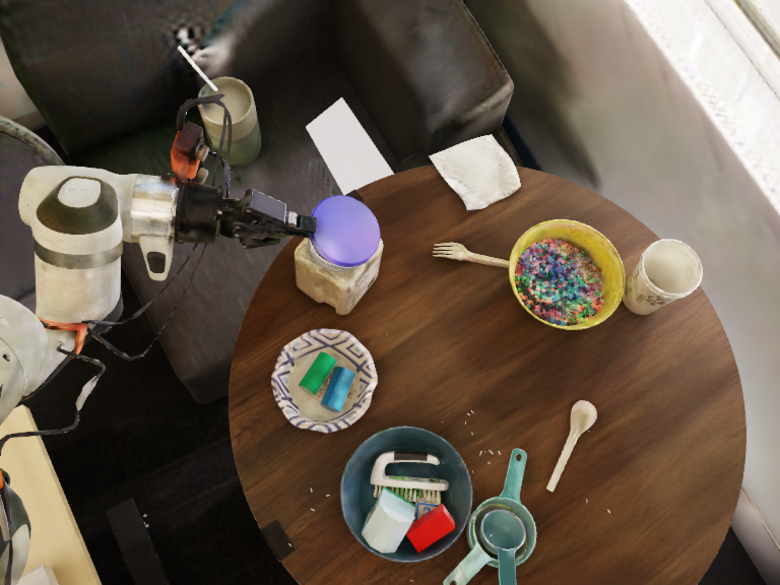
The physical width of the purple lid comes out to 10 centimetres.
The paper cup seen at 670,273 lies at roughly 121 centimetres from the camera.
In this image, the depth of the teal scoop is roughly 110 centimetres.
